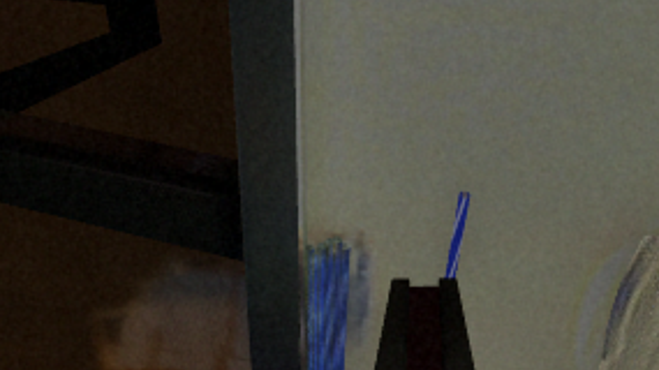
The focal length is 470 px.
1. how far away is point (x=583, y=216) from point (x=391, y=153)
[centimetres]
About 5.5 centimetres
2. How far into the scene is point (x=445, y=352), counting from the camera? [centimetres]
About 7.1 centimetres
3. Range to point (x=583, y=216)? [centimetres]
About 11.8 centimetres
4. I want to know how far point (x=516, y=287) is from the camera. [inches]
About 5.3 inches
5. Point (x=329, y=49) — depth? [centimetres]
About 11.0 centimetres
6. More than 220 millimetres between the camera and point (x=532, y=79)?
No
